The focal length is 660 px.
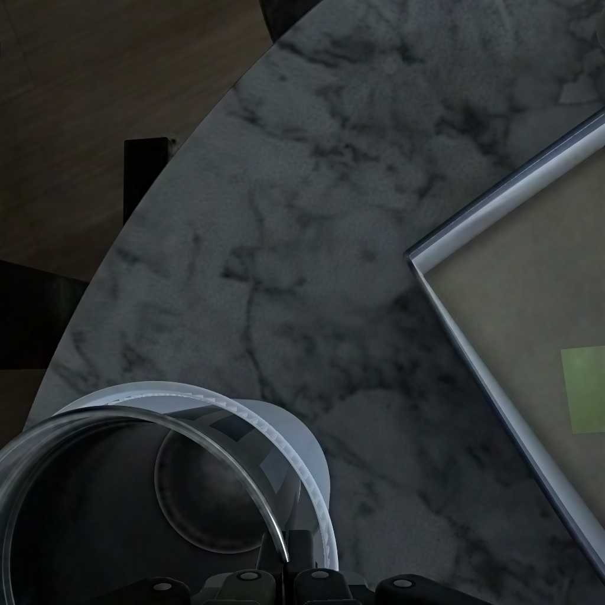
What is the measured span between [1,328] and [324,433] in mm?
378

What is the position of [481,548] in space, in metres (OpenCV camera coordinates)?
(0.087, 0.120, 0.322)

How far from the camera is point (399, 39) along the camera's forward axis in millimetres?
347

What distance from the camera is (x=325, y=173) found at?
0.347 meters

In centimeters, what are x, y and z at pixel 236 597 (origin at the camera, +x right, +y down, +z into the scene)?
(-1.4, 6.1, 13.7)

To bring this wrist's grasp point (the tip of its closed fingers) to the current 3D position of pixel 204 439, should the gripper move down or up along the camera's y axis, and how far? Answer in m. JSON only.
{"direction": "up", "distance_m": 0.042}

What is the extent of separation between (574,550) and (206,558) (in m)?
0.175

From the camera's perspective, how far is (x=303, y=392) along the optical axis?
34.0 cm

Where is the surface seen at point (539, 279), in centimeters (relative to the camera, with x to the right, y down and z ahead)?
(11.6, -1.1, 32.2)

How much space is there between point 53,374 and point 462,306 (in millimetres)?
222

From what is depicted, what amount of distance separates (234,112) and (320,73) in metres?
0.051

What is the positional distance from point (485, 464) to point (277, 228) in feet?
0.524

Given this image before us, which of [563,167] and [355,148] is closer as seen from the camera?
[563,167]

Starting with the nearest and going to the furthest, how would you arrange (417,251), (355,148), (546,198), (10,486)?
(10,486) < (417,251) < (546,198) < (355,148)

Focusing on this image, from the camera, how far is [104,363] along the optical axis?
0.357 m

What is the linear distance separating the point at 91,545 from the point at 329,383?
0.466ft

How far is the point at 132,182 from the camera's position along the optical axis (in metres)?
1.018

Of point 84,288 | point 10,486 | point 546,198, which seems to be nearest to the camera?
point 10,486

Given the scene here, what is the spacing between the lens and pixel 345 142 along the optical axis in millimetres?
347

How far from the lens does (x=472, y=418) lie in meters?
0.327

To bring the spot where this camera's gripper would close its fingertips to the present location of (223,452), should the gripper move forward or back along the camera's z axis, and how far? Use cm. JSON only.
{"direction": "back", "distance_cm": 2.6}

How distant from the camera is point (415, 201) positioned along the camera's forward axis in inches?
13.36

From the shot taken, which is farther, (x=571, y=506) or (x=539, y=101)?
(x=539, y=101)

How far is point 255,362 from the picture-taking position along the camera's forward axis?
0.345 metres

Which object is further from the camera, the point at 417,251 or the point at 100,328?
the point at 100,328

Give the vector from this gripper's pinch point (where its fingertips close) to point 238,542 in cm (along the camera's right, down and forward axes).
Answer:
(-2.4, 2.9, 9.9)

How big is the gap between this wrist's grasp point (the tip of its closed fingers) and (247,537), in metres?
0.103
